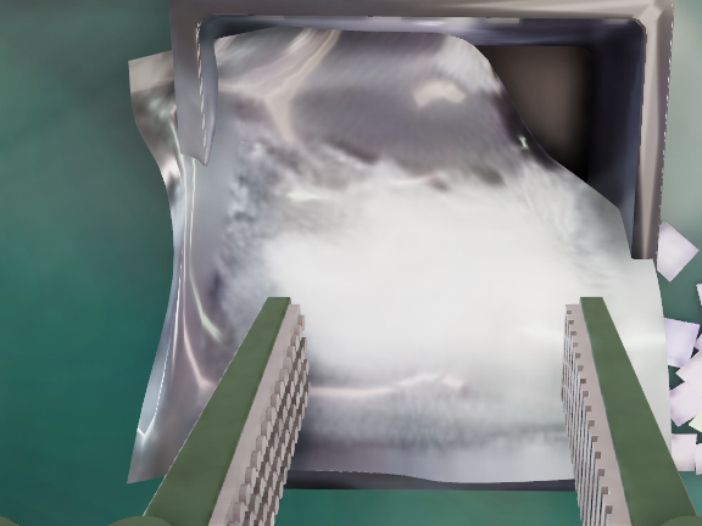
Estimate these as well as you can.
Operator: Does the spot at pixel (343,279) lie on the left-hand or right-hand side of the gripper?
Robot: left
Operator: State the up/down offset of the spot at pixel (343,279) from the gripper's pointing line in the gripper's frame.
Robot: up: 2 mm
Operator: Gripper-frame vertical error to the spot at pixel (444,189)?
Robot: up: 15 mm
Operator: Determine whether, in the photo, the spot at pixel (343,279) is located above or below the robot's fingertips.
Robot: above
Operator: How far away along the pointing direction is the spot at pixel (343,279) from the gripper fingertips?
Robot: about 27 mm
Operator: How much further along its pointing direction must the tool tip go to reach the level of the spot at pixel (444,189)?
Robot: about 51 mm
